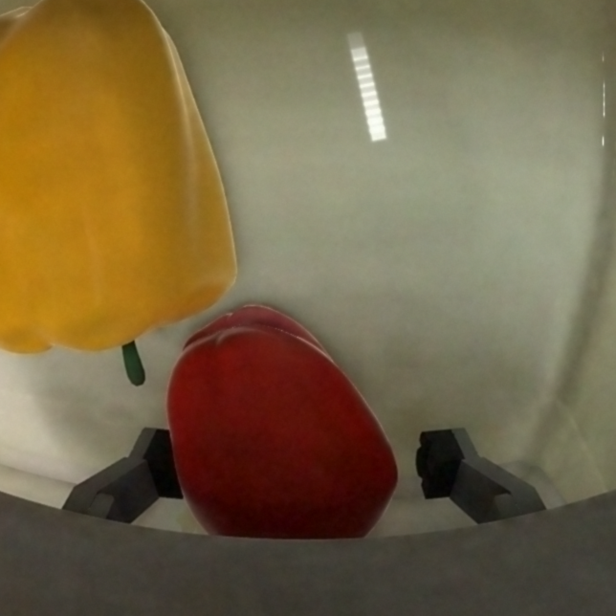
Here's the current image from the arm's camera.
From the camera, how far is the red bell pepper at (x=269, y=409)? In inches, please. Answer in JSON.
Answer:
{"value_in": 4.0}
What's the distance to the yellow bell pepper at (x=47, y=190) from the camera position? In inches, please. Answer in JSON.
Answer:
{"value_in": 2.2}
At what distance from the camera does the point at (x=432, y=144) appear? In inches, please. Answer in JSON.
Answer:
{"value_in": 4.4}
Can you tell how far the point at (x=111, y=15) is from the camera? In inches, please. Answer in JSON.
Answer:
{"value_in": 2.3}
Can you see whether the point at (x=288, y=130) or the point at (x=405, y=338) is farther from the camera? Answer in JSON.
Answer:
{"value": "point at (x=405, y=338)"}
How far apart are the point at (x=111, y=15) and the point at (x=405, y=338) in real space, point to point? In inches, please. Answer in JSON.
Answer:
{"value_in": 5.1}
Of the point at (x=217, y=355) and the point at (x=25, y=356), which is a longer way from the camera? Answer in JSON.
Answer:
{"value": "point at (x=25, y=356)"}
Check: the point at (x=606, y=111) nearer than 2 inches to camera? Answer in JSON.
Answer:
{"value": false}
